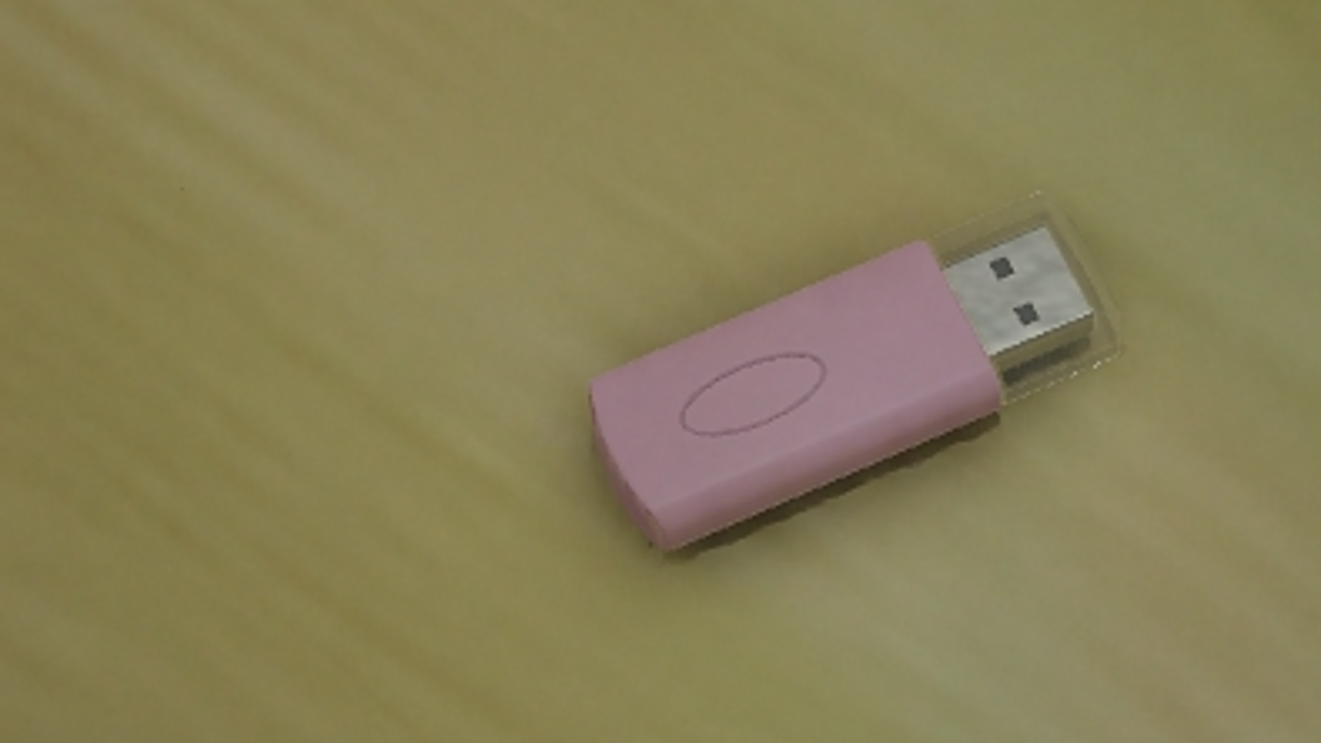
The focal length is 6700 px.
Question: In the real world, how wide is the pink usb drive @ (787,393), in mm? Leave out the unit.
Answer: 20

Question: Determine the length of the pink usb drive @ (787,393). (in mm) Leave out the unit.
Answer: 41

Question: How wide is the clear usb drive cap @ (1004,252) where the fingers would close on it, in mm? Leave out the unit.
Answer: 15

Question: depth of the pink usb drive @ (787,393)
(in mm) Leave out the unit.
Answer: 697

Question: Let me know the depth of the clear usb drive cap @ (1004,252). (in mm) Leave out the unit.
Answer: 705

